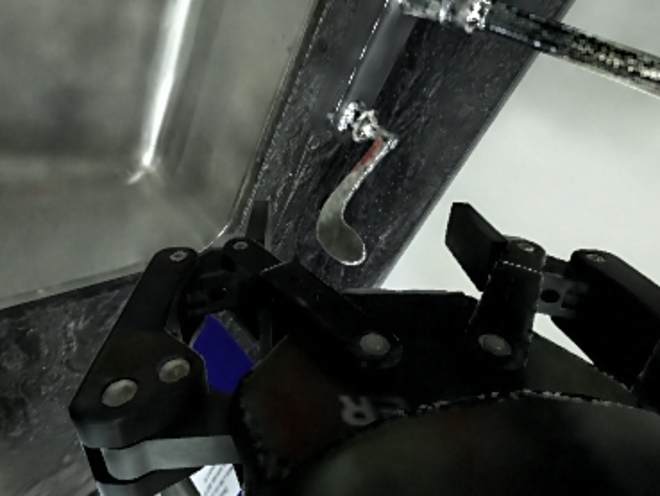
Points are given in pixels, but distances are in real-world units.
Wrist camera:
The vector from the point at x=43, y=2 to the point at x=47, y=355 has a length of 24.7 cm.
From where the picture was taken, the point at x=609, y=4 is about 25.3 cm away.
From the point at x=34, y=430 to the point at x=170, y=255 it is 30.3 cm.
Between the point at x=47, y=355 and the point at x=523, y=283, the greater distance from the camera belongs to the point at x=47, y=355.
The photo places the point at x=170, y=255 at a depth of 11.0 cm.
